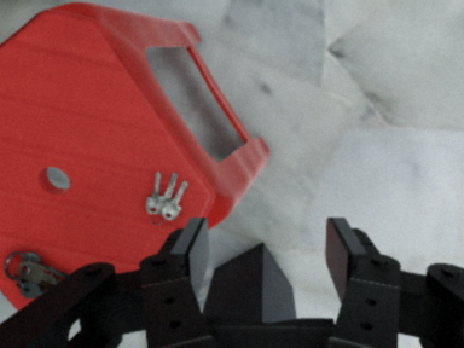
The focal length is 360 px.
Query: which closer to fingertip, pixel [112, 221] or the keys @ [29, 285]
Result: Pixel [112, 221].
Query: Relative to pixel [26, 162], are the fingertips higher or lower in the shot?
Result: Lower.
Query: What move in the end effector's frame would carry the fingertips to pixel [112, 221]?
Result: 0.163m to the left / 0.079m down / 0.215m forward.
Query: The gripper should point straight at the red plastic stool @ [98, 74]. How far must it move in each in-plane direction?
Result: 0.164m to the left / 0.074m up.
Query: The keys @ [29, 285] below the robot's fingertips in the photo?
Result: Yes.
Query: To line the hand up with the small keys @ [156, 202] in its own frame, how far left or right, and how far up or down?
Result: 0.113m to the left / 0.056m down.
